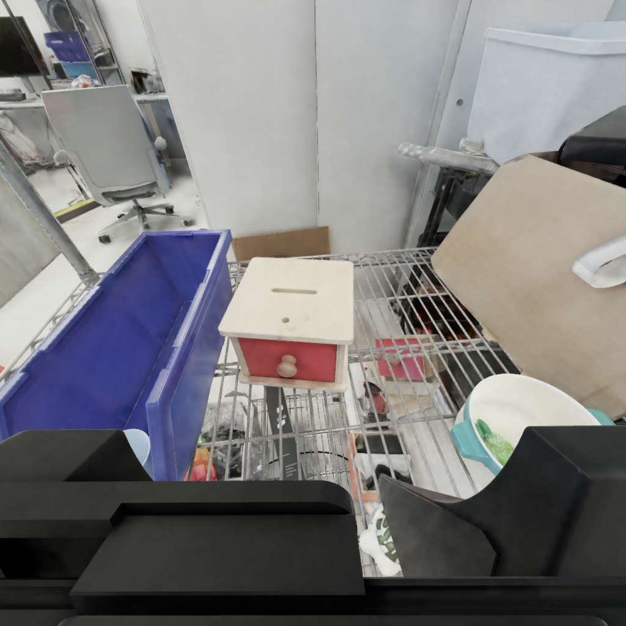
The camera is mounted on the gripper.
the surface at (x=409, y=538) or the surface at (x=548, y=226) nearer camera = The surface at (x=409, y=538).
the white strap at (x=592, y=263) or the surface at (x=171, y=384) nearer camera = The surface at (x=171, y=384).
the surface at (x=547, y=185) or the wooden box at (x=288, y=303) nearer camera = The wooden box at (x=288, y=303).
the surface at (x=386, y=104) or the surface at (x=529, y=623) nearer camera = The surface at (x=529, y=623).
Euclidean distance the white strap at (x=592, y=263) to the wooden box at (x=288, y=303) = 335 mm.
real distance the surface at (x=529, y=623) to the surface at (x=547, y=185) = 526 mm.
